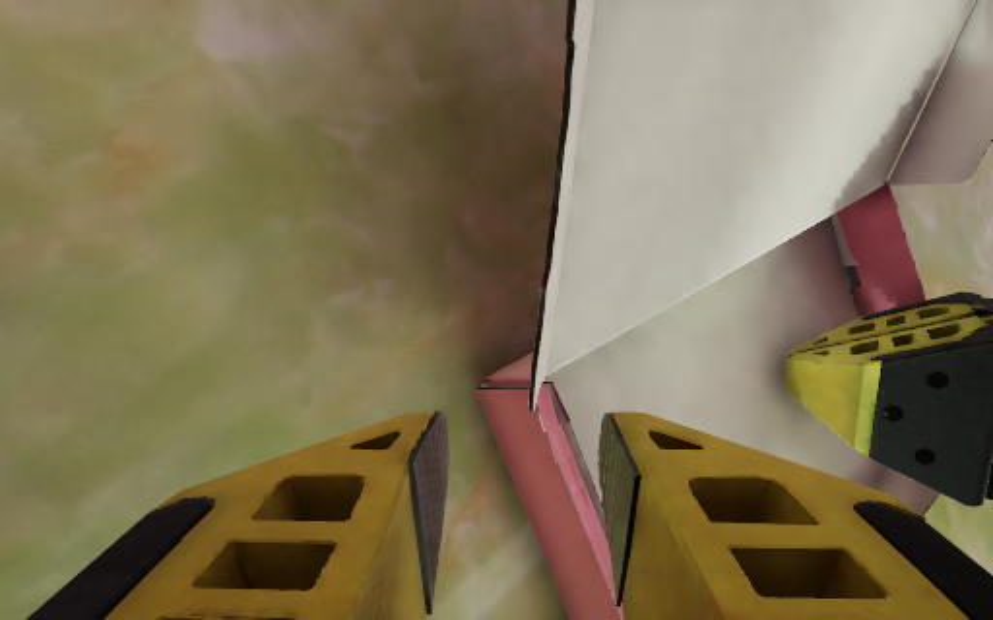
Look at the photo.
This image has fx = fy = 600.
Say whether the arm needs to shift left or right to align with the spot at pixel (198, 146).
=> left
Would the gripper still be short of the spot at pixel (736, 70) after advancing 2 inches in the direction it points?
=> yes
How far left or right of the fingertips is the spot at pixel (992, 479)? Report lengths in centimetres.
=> right: 15.7 centimetres
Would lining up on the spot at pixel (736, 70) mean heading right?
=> yes
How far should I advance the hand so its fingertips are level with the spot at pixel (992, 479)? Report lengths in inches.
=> 2.6 inches
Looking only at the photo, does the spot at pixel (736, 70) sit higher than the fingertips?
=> yes
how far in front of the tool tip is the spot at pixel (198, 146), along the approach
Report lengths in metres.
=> 0.069 metres
